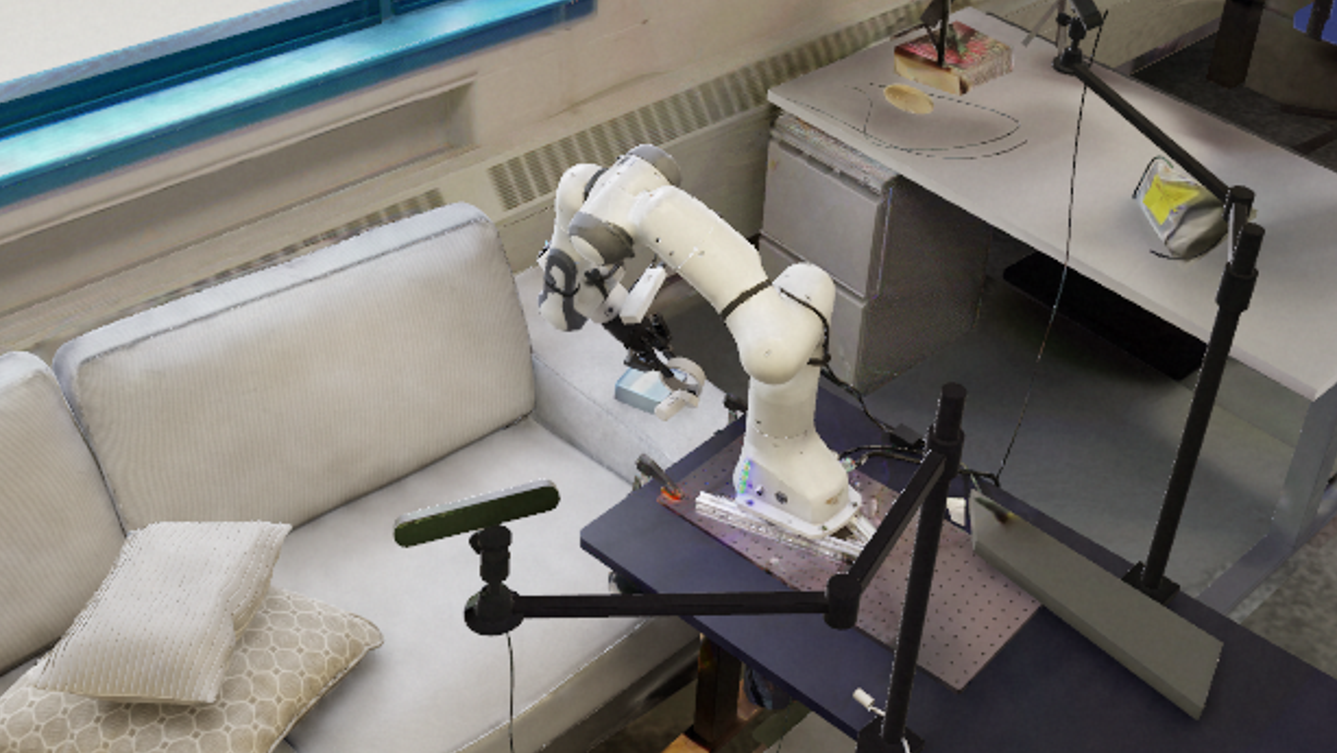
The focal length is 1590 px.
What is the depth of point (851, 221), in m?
3.905
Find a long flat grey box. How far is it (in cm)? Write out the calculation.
Position in the image: (1065, 577)
Edges: (968, 500), (1210, 681)
Size in the image = √((1210 - 968)² + (681 - 500)²) = 302 px
Physical size ≈ 48.2 cm
Distance = focal length · physical size / size in the image = 1590 · 48.2 / 302 = 253.8 cm
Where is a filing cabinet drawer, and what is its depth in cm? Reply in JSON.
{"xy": [814, 225], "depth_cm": 401.1}
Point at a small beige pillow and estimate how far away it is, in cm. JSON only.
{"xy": [145, 610], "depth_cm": 249.7}
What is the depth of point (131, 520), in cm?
289.2
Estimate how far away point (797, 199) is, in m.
4.025
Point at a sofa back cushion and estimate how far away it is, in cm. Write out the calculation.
Position in the image: (354, 352)
Edges: (100, 462), (523, 311)
Size in the image = √((523 - 100)² + (462 - 311)²) = 449 px
Physical size ≈ 90.0 cm
Distance = focal length · physical size / size in the image = 1590 · 90.0 / 449 = 318.7 cm
